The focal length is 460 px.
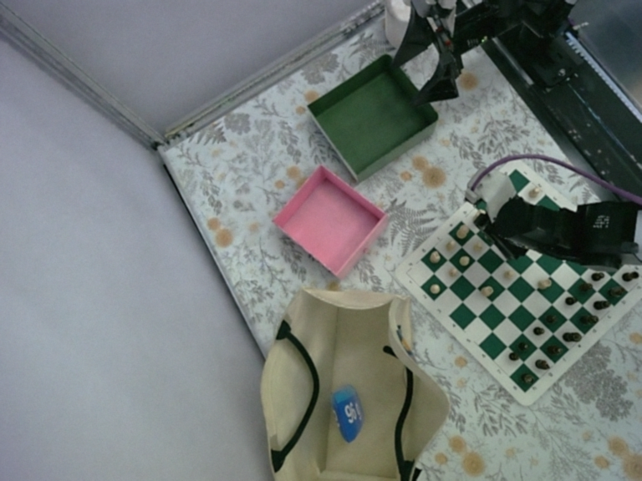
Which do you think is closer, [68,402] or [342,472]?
[68,402]

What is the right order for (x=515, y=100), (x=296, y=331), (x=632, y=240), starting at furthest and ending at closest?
(x=515, y=100), (x=296, y=331), (x=632, y=240)

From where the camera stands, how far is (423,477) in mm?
821

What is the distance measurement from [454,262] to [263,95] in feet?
1.80

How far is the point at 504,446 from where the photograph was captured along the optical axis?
31.94 inches

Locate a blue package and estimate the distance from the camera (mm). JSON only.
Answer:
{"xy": [352, 412], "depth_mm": 758}

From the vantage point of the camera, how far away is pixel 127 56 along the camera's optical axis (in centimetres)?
87.7

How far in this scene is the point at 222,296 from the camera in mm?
979

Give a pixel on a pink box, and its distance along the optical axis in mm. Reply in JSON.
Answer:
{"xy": [308, 220], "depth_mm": 947}

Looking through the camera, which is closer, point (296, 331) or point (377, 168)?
point (296, 331)

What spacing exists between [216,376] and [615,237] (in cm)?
58.0

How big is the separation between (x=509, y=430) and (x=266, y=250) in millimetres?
565

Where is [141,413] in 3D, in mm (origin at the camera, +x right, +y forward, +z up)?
(-186, 477, -180)

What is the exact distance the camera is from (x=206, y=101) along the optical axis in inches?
43.68

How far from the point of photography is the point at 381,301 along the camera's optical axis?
76.9 centimetres

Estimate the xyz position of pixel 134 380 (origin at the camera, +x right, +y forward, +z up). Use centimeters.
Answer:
(-20.3, 49.9, -15.2)

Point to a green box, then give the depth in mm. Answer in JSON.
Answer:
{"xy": [387, 125], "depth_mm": 964}

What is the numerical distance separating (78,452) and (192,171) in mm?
727

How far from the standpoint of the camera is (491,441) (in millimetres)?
816

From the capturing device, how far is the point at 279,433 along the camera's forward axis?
0.67m
